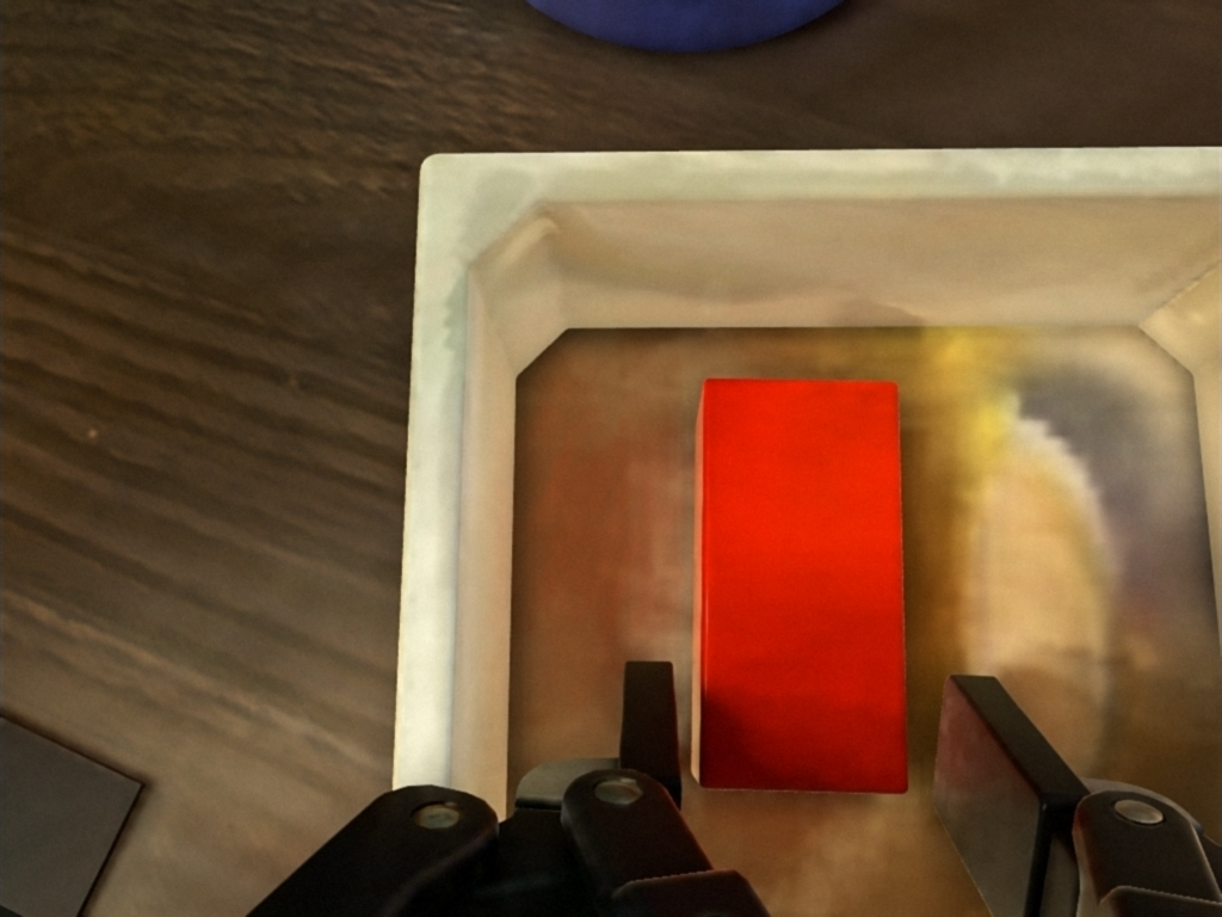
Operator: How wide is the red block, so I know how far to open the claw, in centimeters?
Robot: 3.0
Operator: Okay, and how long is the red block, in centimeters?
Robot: 5.9
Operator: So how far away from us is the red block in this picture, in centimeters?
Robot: 16.4
